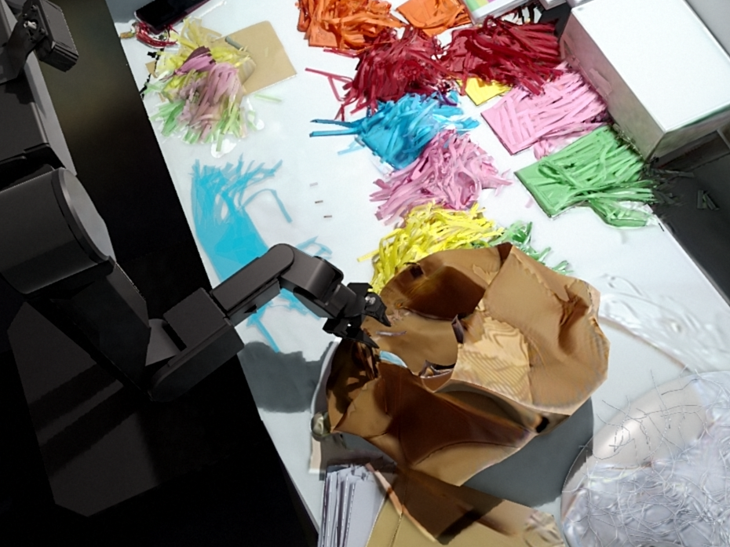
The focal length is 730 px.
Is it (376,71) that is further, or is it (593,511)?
(376,71)

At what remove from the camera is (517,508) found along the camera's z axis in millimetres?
1244

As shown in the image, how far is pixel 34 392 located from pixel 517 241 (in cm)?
127.2

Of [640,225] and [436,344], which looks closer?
[436,344]

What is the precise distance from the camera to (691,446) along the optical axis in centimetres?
127.6

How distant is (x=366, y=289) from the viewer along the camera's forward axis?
126.0 centimetres

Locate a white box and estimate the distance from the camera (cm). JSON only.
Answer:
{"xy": [662, 44], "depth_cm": 151.4}

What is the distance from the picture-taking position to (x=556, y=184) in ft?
4.990

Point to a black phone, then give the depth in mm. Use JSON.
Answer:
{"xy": [164, 5], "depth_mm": 1709}

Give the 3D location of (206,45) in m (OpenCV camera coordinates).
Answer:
(-0.350, -0.503, 1.614)

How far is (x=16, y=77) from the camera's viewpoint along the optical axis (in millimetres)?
881

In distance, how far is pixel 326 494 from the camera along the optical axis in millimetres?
1271

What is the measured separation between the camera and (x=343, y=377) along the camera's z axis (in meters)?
1.345

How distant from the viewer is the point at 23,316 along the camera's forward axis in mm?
1943

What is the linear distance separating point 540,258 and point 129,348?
81.3 centimetres

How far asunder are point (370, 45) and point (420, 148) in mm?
302

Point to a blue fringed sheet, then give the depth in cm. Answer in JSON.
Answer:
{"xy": [239, 241], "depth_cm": 147.4}

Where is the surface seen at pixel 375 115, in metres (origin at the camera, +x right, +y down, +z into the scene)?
(0.023, -0.336, 1.556)

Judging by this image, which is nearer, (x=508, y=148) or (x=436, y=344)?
(x=436, y=344)

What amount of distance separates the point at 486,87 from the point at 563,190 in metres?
0.297

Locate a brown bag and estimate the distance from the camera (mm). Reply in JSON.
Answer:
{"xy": [538, 355], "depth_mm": 1213}
